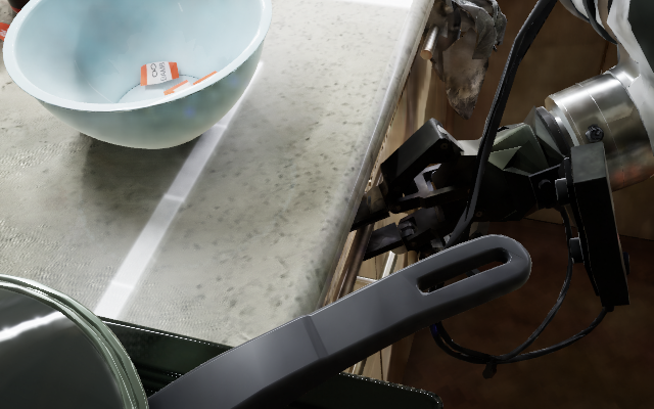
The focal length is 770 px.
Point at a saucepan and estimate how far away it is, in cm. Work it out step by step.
Pixel: (254, 363)
Opposite edges: (327, 305), (354, 363)
Apparent size = √((354 − 327)² + (363 − 305)²) = 64 px
Real size ≈ 2.3 cm
Depth = focal length × real size ÷ apparent size = 770 × 2.3 ÷ 64 = 27.7 cm
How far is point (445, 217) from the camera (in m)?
0.602
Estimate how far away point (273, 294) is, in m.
0.469
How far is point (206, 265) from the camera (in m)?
0.488
